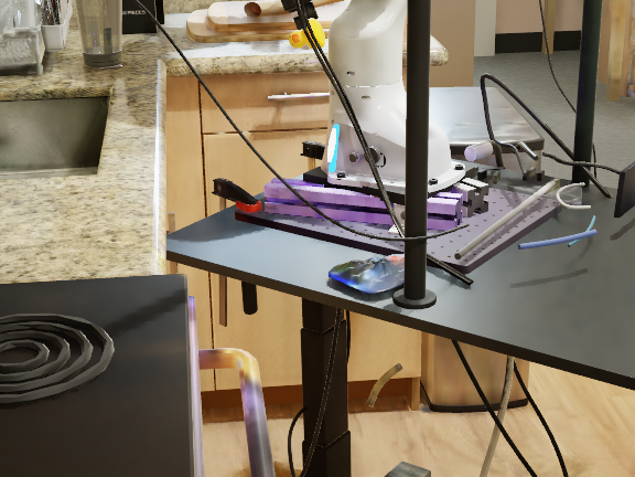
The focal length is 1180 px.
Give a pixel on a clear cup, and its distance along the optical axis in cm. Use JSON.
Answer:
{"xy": [92, 17], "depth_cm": 222.8}

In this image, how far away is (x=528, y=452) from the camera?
2558 millimetres

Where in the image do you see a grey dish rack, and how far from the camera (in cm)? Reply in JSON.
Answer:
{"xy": [14, 51], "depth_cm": 219.2}

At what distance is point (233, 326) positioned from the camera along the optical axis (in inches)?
101.52

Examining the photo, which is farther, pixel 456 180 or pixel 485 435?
pixel 485 435

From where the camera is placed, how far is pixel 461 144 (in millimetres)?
2494

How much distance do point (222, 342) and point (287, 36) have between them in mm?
676

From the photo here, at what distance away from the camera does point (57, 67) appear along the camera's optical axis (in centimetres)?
227.8

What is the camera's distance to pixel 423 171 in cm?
144.5

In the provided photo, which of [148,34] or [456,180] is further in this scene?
[148,34]

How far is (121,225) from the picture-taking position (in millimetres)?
1456

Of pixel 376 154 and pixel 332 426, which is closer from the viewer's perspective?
pixel 376 154

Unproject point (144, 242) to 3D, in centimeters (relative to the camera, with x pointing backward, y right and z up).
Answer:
(-140.3, -20.5, -0.5)

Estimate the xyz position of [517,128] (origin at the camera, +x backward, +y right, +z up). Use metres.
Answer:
(-2.574, 0.434, 0.238)

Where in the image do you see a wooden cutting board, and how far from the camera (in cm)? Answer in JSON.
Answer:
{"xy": [200, 27], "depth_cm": 255.3}

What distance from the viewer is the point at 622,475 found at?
2.470m

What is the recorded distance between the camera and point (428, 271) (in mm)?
1610

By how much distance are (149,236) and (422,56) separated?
38.9 centimetres

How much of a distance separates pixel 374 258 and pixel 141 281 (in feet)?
1.408

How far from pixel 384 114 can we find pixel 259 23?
32.70 inches
